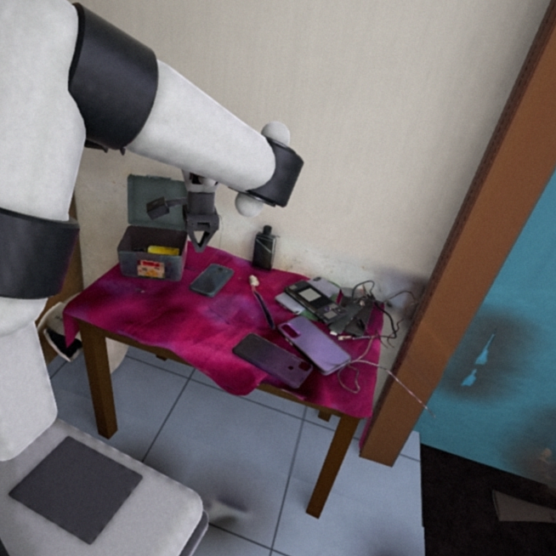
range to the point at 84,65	30 centimeters
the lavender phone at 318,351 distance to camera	88 centimeters
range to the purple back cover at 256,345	88 centimeters
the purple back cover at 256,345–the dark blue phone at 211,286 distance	21 centimeters
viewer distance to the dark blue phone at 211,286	101 centimeters
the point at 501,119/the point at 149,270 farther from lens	the point at 149,270
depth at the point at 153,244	109 centimeters
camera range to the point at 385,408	108 centimeters
